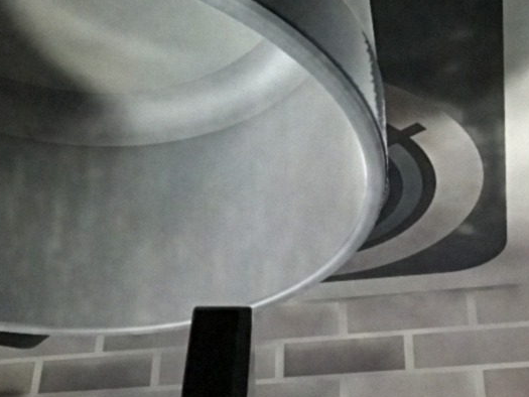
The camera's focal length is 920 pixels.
How far forward until the jaws are level with the point at (248, 227)? Roughly is fine. Spell it out. Answer: Seven centimetres.
Estimate how much forward motion is left before the fingertips come level with the point at (221, 75). Roughly is fine. Spell it out. Answer: Ten centimetres.
Left or right: where is the point at (221, 75) relative to the jaws? Answer: Left.
The point at (248, 227), relative to the gripper: left side or right side? Answer: Left.
